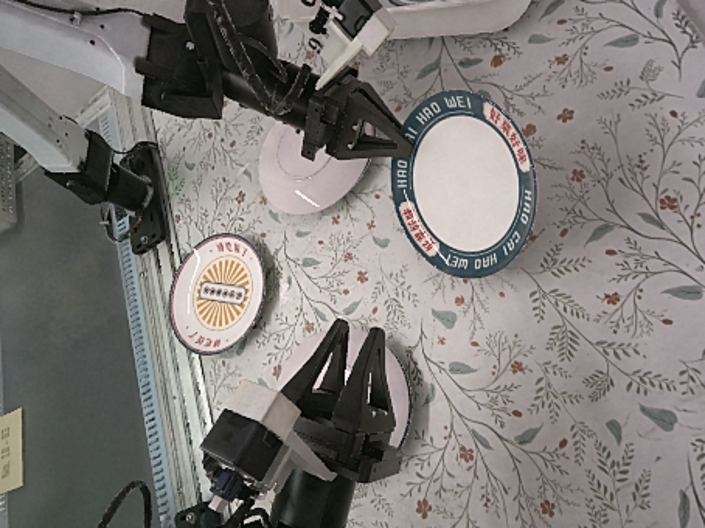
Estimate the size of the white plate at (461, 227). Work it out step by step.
Real span ≈ 17.7 cm
Edge pixels: (463, 90), (463, 277)
Span in pixels = 277 - 90 = 187 px
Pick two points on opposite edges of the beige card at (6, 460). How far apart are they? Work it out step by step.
Real span ≈ 13.5 cm
Edge pixels: (6, 415), (6, 492)
Span in pixels = 492 - 415 = 77 px
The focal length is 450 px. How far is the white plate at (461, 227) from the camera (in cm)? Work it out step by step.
Distance = focal length × real span / span in pixels = 450 × 17.7 / 187 = 42.6 cm
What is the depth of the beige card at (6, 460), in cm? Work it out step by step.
Distance = focal length × real span / span in pixels = 450 × 13.5 / 77 = 78.9 cm
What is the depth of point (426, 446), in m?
0.499
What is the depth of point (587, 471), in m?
0.430
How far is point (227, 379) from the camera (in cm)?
63.4
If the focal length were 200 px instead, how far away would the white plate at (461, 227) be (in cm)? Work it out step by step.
Distance = focal length × real span / span in pixels = 200 × 17.7 / 187 = 18.9 cm
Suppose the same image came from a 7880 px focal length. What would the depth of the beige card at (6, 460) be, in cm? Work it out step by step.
Distance = focal length × real span / span in pixels = 7880 × 13.5 / 77 = 1381.6 cm
